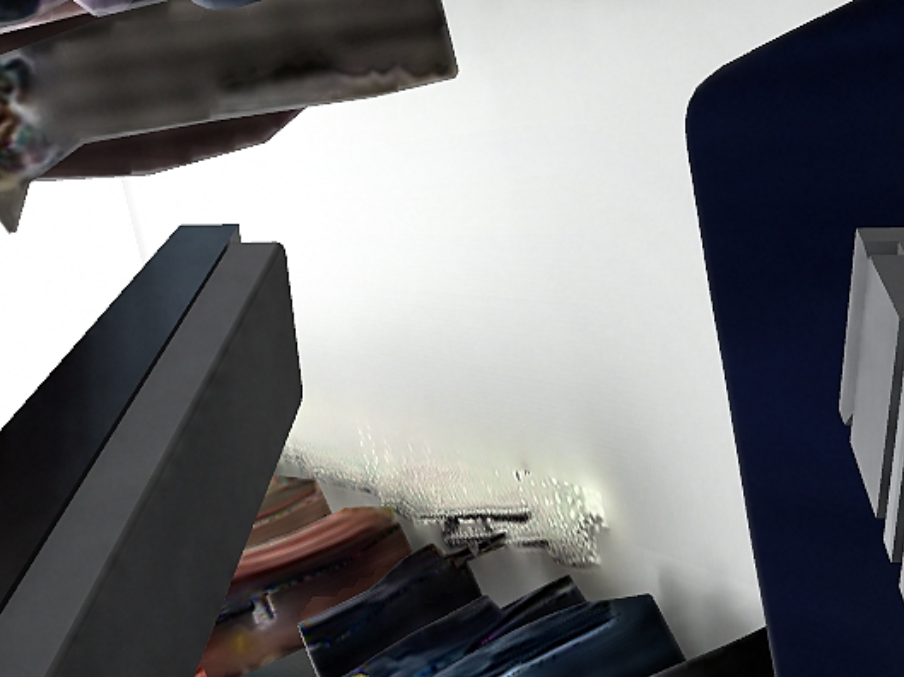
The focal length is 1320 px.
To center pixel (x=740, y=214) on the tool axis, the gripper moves 4 centimetres right and 8 centimetres down.
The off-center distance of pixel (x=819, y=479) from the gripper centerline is 5 centimetres right.
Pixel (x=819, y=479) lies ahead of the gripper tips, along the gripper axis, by 18 centimetres.
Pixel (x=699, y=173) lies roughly 26 centimetres from the fingertips.
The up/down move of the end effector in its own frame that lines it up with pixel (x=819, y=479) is 13 centimetres down.
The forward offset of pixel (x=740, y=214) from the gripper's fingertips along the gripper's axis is 23 centimetres.
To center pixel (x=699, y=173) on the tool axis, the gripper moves 3 centimetres right and 8 centimetres down.
